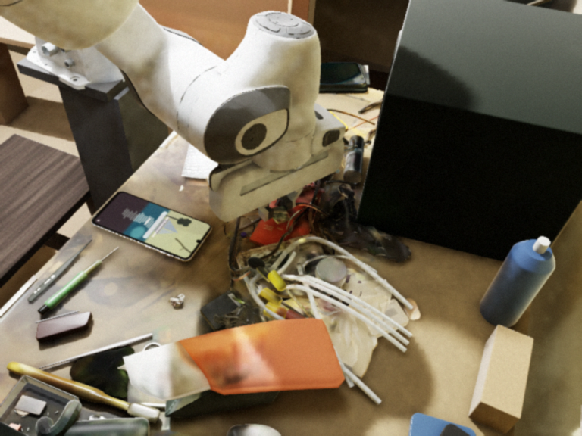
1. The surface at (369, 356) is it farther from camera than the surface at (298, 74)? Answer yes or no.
yes
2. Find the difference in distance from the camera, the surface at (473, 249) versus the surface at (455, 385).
I'd say 130 mm.
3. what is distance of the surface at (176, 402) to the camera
The surface at (176, 402) sits about 584 mm away.
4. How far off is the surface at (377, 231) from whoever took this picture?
Depth: 788 mm.
